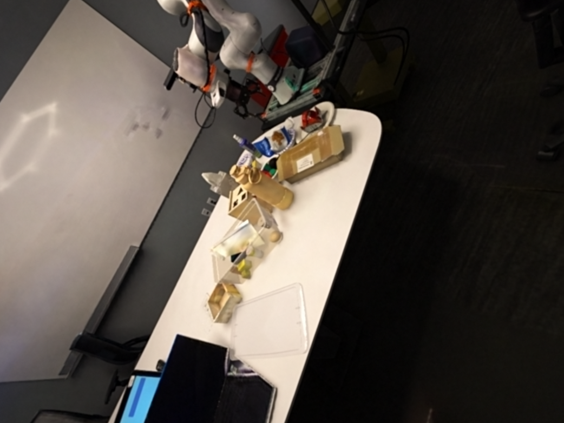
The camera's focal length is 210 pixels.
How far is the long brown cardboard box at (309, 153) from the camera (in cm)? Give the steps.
True span ≈ 13.6 cm
Opposite edges: (303, 140), (318, 171)
Apparent span = √((318 - 303)² + (171 - 140)²) = 34 px
Depth = focal length × true span / apparent span = 210 × 13.6 / 34 = 84.0 cm
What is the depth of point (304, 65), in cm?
121.6
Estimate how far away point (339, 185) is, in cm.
72.1
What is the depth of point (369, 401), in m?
1.061
